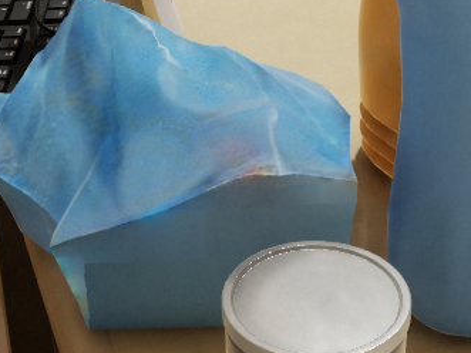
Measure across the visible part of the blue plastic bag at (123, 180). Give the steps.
Physical size ≈ 19.0 cm
Endpoints: (34, 241), (287, 69)
Size in pixels = √((287 − 34)² + (241 − 69)²) = 306 px
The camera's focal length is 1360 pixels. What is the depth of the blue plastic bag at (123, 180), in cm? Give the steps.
Depth = focal length × physical size ÷ size in pixels = 1360 × 19.0 ÷ 306 = 84.4 cm
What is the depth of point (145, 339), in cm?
78.4
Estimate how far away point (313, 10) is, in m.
1.139
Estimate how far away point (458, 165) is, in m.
0.722
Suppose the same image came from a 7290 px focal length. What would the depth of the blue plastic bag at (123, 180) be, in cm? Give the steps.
Depth = focal length × physical size ÷ size in pixels = 7290 × 19.0 ÷ 306 = 452.6 cm
